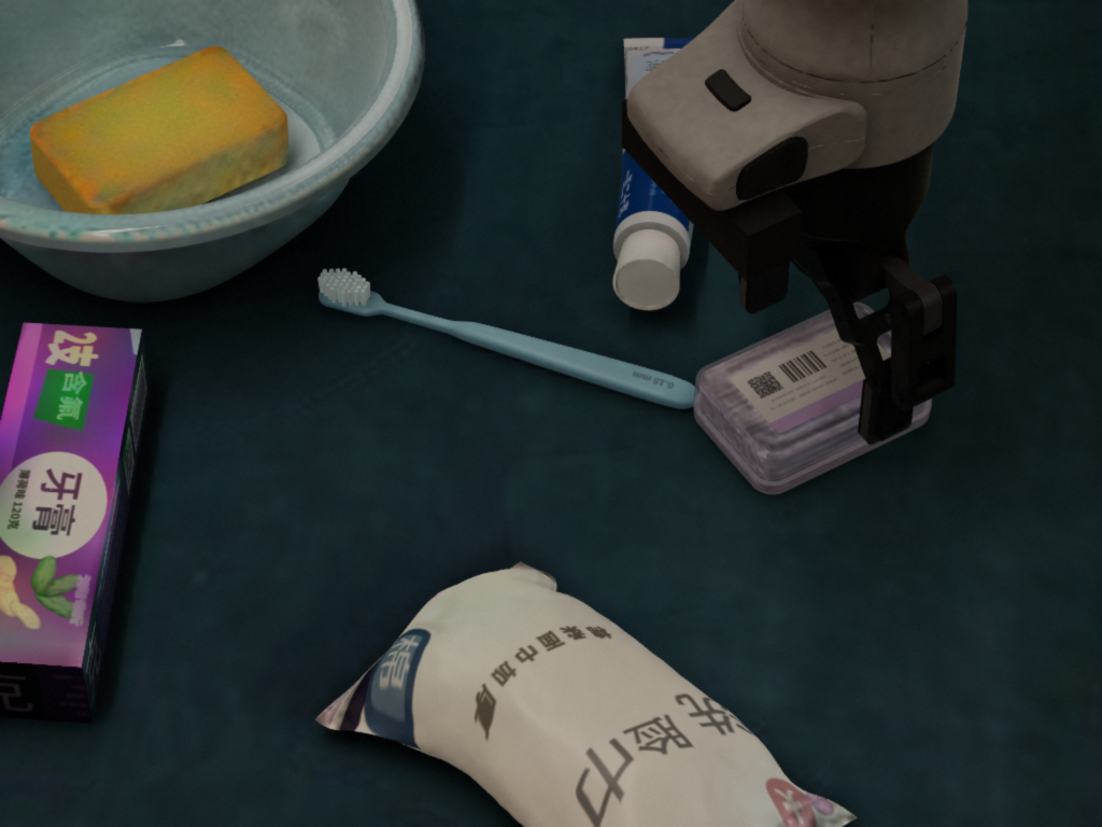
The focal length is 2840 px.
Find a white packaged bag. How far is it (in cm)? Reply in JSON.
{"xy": [488, 655], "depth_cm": 113.8}
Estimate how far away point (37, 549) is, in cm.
118.3
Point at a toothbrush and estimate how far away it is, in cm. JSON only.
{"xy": [676, 389], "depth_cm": 128.3}
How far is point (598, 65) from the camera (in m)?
1.445
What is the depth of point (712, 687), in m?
1.180
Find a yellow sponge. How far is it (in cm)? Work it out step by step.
Position in the image: (186, 140)
Endpoints: (49, 192), (272, 96)
Apparent span = √((272 - 49)² + (192 - 96)²) = 243 px
Actual span ≈ 11.6 cm
Depth = focal length · actual span / apparent span = 2840 · 11.6 / 243 = 135.6 cm
